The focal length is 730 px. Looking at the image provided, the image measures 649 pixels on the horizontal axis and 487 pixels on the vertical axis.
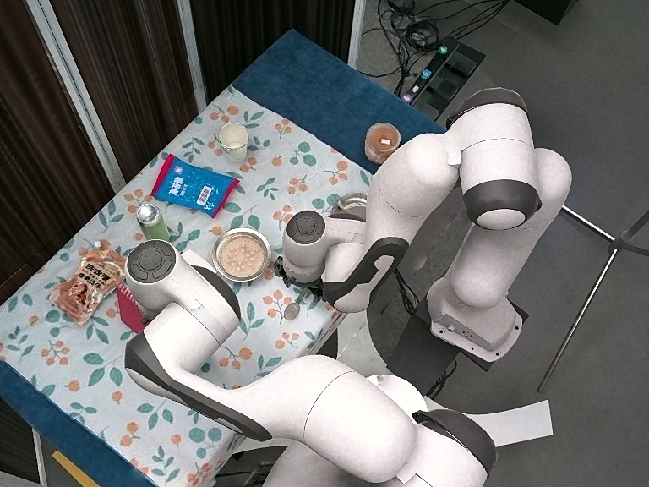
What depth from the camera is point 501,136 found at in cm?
103.2

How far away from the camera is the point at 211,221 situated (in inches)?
68.50

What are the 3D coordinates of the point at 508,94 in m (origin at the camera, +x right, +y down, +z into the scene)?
(0.271, -0.220, 1.070)

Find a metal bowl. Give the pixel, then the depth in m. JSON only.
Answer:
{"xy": [242, 234], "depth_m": 1.700}

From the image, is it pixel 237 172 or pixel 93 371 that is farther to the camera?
pixel 237 172

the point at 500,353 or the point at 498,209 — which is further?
the point at 500,353

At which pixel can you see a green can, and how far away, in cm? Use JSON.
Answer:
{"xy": [155, 220], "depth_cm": 158.9}

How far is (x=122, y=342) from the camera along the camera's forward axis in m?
1.61

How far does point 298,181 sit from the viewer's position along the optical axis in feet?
5.89

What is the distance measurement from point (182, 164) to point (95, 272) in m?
0.34

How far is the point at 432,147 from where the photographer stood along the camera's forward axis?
1068mm

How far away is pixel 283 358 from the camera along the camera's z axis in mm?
1610

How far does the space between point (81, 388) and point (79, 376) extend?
2.7cm

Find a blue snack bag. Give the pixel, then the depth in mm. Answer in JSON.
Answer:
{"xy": [177, 190], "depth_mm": 1738}

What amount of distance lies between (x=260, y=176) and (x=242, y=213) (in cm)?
11.1

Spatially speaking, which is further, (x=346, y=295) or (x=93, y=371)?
(x=93, y=371)

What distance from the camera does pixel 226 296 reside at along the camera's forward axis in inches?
40.58

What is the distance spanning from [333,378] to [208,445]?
742 millimetres

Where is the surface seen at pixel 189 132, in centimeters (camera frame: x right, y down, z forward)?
(-34.0, -28.0, 183.3)

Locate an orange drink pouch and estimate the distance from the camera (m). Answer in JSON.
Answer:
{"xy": [110, 263], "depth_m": 1.655}

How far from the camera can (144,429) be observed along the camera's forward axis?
1.53 m

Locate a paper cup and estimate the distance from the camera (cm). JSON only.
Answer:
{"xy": [232, 136], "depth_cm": 179.4}
